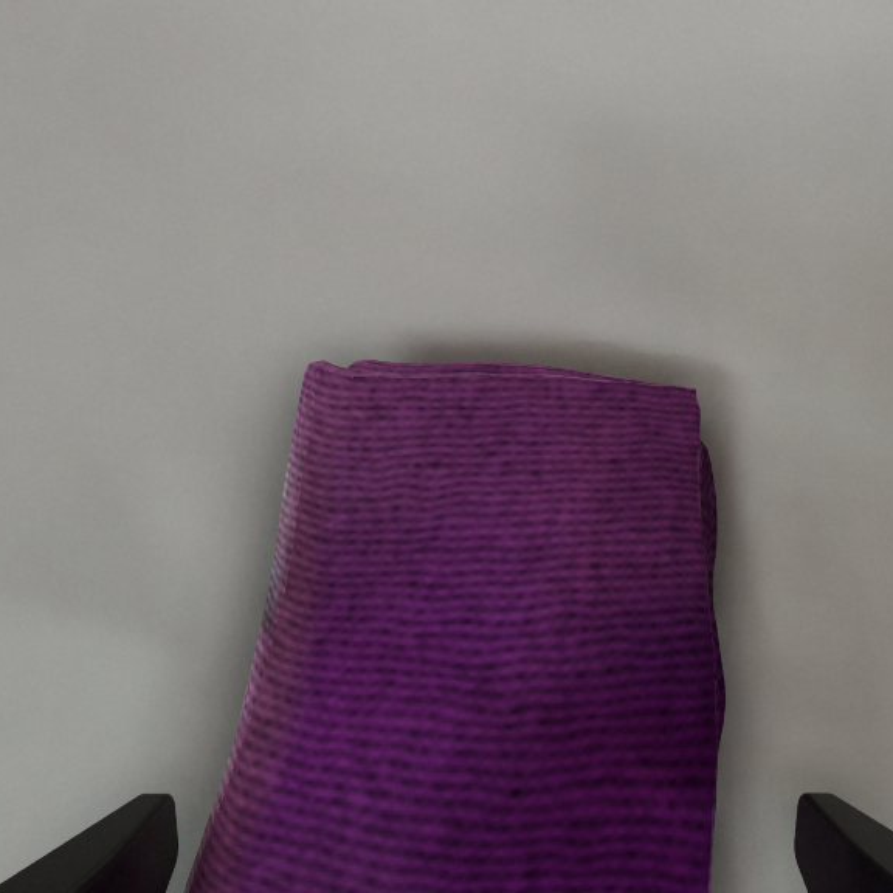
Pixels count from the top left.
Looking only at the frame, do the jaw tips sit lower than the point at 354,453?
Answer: Yes.
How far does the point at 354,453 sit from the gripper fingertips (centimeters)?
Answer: The point at 354,453 is 5.7 cm away.
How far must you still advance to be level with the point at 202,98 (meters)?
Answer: Approximately 0.078 m.
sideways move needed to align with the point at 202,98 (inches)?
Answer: Maybe 2.4 in left.
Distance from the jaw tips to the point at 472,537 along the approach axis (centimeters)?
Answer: 1.5 cm from the fingertips.
